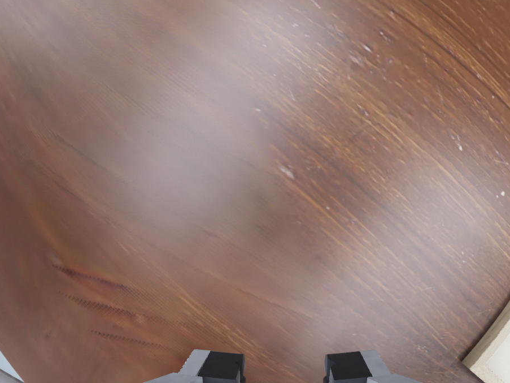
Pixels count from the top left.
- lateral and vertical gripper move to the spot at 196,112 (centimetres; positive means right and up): [-5.2, 10.4]
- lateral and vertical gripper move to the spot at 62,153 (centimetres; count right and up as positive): [-15.2, 8.2]
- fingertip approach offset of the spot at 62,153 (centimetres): 8.0
